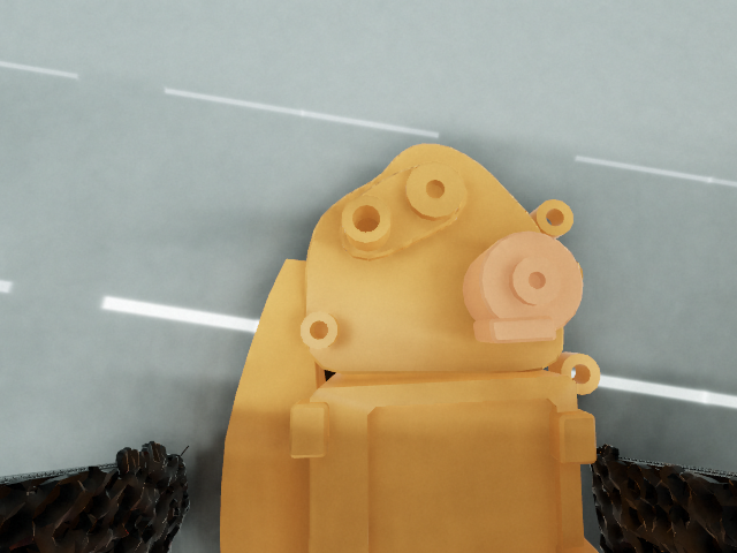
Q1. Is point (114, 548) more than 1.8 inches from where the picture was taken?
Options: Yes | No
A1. Yes

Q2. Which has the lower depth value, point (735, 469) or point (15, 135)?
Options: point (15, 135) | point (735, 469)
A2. point (735, 469)

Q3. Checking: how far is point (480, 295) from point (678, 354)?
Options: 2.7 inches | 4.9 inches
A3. 2.7 inches

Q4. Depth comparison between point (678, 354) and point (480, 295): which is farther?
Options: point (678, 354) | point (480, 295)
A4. point (678, 354)

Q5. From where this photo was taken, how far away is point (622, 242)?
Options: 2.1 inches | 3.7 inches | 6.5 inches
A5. 3.7 inches

